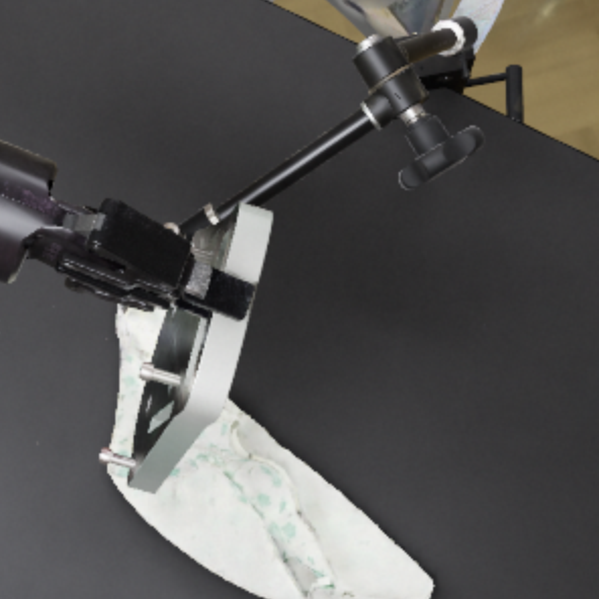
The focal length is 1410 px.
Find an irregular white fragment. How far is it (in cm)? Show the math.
Location: (225, 478)
Endpoints: (228, 580), (317, 474)
Apparent size = sqrt((317 - 228)**2 + (580 - 474)**2) = 138 px
Actual size ~ 12.2 cm
Depth = focal length * actual size / apparent size = 1410 * 12.2 / 138 = 124.7 cm
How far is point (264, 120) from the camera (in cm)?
133.8
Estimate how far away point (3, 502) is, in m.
1.262
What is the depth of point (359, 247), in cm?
130.2
